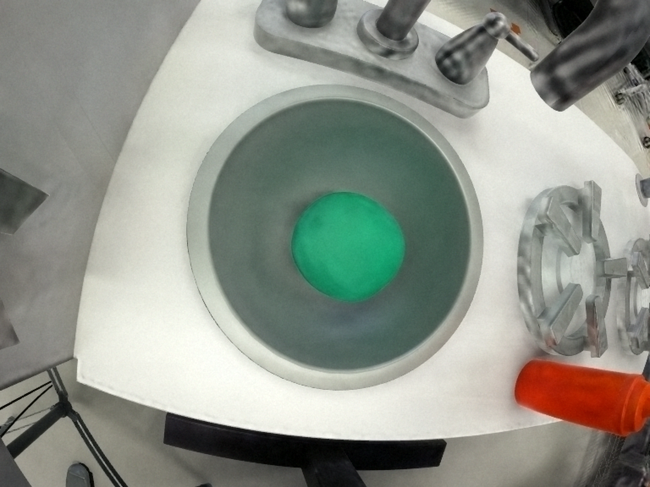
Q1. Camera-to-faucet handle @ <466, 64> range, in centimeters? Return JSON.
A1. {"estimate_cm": 15.4}

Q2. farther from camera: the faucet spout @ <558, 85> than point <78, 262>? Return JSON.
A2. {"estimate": false}

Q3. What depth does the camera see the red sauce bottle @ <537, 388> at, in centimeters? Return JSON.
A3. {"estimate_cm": 15.4}

